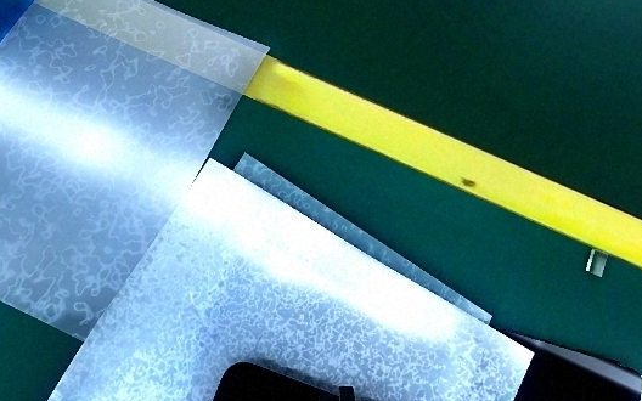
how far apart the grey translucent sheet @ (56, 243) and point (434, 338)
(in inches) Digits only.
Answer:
11.0
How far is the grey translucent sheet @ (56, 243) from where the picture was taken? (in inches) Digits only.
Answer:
9.6
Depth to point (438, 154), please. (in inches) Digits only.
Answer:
10.0
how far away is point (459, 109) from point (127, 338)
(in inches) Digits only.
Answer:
11.8
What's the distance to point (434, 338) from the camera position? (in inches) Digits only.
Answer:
8.5
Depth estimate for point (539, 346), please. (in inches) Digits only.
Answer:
9.5
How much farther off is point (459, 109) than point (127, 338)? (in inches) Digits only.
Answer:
1.6
